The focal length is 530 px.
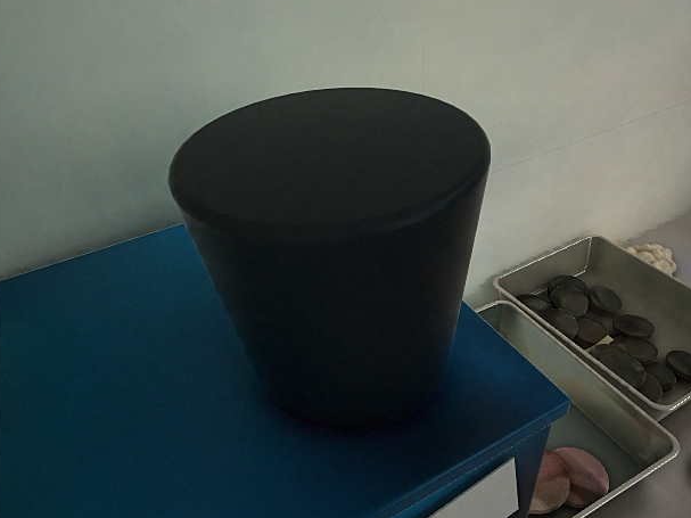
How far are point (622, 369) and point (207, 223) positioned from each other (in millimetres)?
558

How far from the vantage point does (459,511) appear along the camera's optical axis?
26.3 cm

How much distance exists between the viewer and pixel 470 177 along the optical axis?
193 millimetres

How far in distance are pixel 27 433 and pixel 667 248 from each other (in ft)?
2.694

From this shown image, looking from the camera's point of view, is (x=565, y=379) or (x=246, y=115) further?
(x=565, y=379)

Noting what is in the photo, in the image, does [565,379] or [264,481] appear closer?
[264,481]

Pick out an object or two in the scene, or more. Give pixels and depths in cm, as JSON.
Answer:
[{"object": "dark pot", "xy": [304, 237], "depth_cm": 17.4}, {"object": "dark round disc", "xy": [605, 301], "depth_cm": 70.0}]

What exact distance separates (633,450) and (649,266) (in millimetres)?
270

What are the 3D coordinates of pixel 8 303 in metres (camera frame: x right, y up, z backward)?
(-0.228, -0.030, -0.368)

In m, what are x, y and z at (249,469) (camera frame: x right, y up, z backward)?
(-0.045, -0.100, -0.250)

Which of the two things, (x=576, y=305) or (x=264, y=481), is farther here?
(x=576, y=305)

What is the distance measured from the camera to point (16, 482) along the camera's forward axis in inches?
10.10

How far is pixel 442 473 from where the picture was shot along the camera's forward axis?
24.0 cm

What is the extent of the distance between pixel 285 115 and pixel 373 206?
94 mm

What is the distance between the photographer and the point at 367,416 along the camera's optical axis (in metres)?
0.249

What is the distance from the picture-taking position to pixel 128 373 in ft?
1.003

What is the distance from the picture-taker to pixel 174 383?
297mm

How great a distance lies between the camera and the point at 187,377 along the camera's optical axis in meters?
0.300
